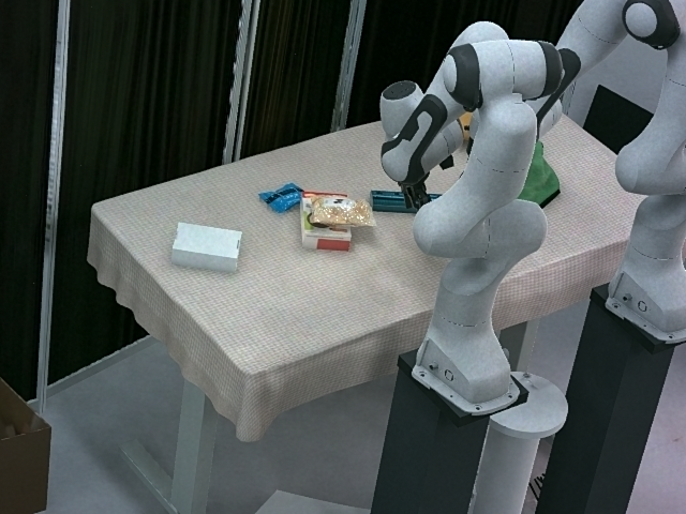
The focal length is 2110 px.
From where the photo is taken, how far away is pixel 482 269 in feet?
13.058

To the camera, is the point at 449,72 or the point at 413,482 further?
the point at 413,482

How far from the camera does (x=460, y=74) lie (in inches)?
146.79

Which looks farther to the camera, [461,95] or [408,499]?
[408,499]

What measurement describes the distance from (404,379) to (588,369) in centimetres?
52.1

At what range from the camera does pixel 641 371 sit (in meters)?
4.454

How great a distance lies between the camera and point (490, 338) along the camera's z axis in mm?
4069

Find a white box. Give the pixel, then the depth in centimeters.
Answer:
(211, 246), 432.0 centimeters

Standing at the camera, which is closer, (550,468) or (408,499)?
(408,499)

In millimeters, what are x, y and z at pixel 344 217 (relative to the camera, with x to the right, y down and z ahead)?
(3, -82, 4404)

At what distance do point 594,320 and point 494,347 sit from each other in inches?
17.87

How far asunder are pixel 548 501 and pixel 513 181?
1.189 m

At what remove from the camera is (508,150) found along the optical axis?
3.754 metres

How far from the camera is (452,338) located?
4045mm

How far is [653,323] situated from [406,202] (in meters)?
0.566

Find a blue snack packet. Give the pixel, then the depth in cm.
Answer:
(293, 197), 453.2 cm

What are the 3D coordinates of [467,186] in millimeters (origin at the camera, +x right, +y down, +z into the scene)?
(227, -128, 3847)

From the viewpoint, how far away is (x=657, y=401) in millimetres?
4564

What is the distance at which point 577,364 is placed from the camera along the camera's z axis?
14.902 feet
